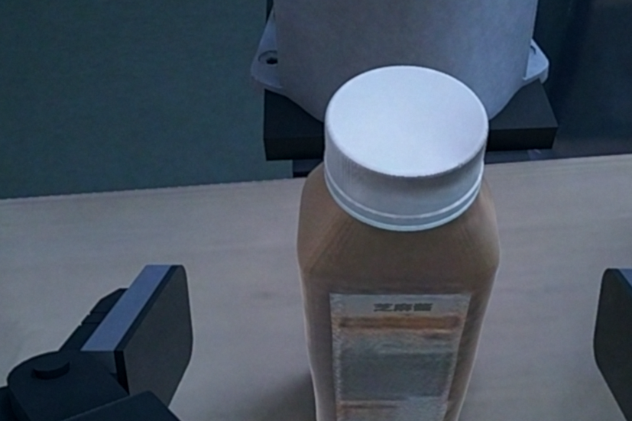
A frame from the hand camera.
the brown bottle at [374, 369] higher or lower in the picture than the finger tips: lower
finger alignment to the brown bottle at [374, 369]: 5 millimeters to the left / 61 millimeters down
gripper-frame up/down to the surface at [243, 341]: 97 millimeters down
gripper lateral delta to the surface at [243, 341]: 66 millimeters to the left
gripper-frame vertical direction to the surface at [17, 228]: down
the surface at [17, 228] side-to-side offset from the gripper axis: 193 millimeters to the left
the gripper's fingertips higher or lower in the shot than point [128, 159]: lower
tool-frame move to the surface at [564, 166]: 105 millimeters to the right / 44 millimeters down / 263 millimeters forward
